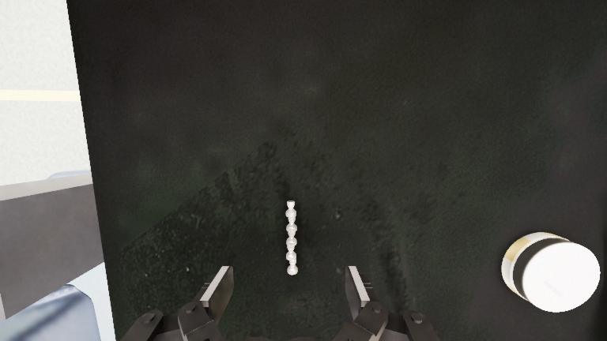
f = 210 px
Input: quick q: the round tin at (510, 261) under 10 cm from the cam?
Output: no
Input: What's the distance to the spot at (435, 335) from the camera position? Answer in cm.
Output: 9.7 cm
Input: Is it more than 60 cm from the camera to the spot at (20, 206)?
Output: no
